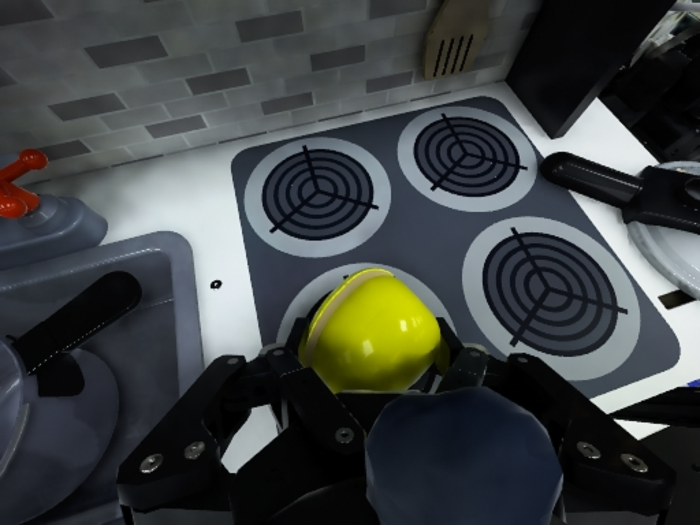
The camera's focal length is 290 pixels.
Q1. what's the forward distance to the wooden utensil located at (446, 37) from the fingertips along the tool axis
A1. 0.087m.

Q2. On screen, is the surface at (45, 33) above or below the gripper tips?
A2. Above.

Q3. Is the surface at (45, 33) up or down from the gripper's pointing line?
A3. Up.

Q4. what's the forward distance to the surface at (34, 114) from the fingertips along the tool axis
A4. 0.048m.

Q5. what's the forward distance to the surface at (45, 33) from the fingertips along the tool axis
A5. 0.023m.

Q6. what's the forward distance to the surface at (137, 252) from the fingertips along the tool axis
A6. 0.042m.

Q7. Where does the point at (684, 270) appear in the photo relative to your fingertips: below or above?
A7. Above.

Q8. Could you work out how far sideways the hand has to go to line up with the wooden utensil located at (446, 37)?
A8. Right 0.061m.

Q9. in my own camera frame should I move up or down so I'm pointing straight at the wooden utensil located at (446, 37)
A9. Up.

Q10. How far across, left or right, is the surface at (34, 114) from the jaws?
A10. Left 0.225m.

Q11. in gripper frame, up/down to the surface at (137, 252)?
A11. Up 0.039m.

